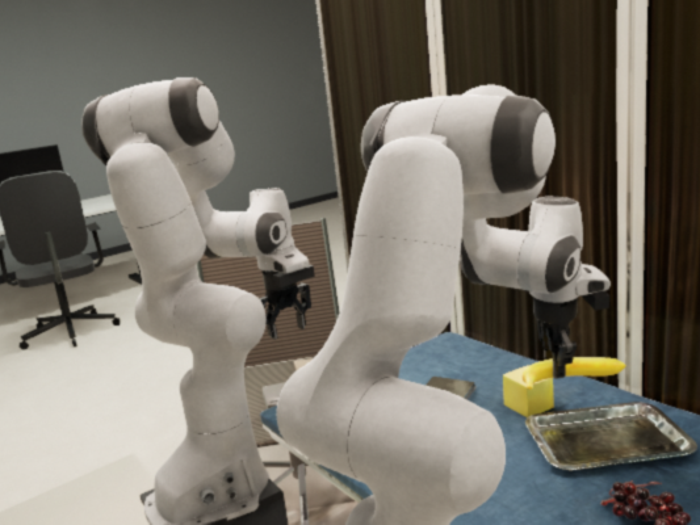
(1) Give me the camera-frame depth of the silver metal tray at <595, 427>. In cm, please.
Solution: The silver metal tray at <595, 427> has a depth from the camera of 121.9 cm.
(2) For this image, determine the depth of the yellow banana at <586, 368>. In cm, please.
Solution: The depth at the yellow banana at <586, 368> is 119.0 cm.
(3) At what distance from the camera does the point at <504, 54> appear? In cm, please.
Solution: The depth at the point at <504, 54> is 147.2 cm.
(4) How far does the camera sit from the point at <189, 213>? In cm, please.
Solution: The point at <189, 213> sits 95.3 cm from the camera.
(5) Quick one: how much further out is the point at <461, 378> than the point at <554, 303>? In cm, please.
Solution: Compared with the point at <554, 303>, the point at <461, 378> is farther from the lens by 34.8 cm.
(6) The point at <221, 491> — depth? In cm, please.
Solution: Relative to the camera, the point at <221, 491> sits at a depth of 106.1 cm.
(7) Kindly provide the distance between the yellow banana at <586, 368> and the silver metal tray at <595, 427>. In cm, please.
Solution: distance from the yellow banana at <586, 368> to the silver metal tray at <595, 427> is roughly 12.4 cm
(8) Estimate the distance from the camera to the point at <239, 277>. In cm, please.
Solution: Relative to the camera, the point at <239, 277> sits at a depth of 227.7 cm.
